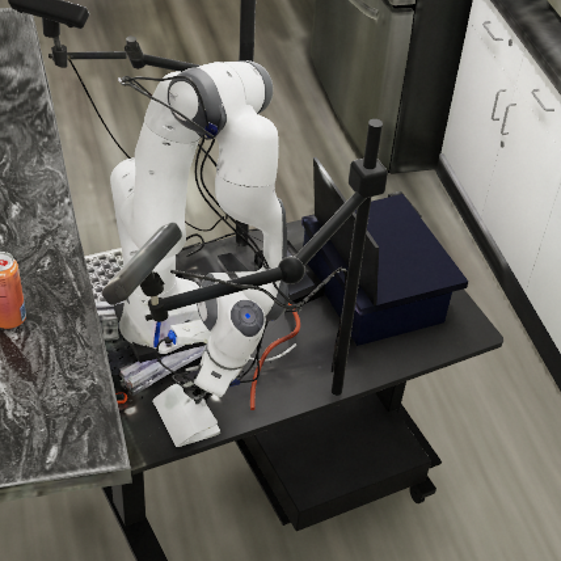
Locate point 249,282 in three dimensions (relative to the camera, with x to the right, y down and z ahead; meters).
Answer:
(-0.051, 0.004, 1.789)

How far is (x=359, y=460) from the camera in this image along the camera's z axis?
2913 mm

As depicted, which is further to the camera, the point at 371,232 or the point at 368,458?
the point at 368,458

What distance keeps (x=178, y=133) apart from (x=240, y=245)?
714 mm

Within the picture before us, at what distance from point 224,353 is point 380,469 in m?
0.994

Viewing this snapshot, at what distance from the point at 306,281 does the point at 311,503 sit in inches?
24.42

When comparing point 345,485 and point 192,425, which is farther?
point 345,485

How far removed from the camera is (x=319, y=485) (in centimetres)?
284.4

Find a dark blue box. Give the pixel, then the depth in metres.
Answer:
[403, 313], 2.500 metres

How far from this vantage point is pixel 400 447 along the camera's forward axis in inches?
116.33

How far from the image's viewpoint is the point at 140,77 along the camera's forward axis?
1911 millimetres

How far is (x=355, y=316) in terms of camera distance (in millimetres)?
2481

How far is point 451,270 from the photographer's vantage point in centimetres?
253.8

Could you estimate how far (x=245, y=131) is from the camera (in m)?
1.924

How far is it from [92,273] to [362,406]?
89.5cm

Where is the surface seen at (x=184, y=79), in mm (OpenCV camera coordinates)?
(-166, -347, 1896)

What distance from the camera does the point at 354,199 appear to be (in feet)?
6.478

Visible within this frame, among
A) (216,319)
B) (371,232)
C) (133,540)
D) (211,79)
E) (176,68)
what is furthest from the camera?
(133,540)
